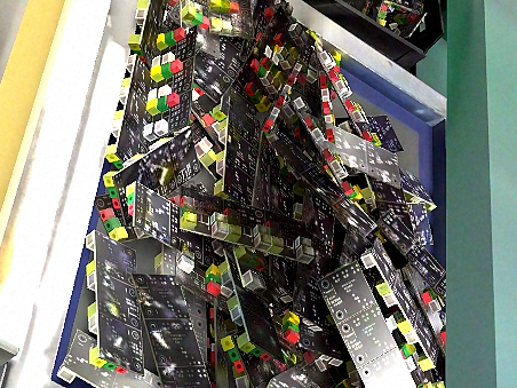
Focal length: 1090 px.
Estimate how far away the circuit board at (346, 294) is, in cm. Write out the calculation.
Real span ≈ 3.6 cm
Opposite edges: (334, 270), (356, 313)
Span in pixels = sqrt((356 - 334)^2 + (313 - 270)^2) = 48 px
Depth = focal length * real span / span in pixels = 1090 * 3.6 / 48 = 81.8 cm
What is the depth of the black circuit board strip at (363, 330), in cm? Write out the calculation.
Real span ≈ 3.6 cm
Opposite edges: (355, 314), (377, 358)
Span in pixels = sqrt((377 - 355)^2 + (358 - 314)^2) = 49 px
Depth = focal length * real span / span in pixels = 1090 * 3.6 / 49 = 80.1 cm
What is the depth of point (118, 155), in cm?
81.2
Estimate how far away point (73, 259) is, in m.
0.740
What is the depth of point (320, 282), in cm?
80.8
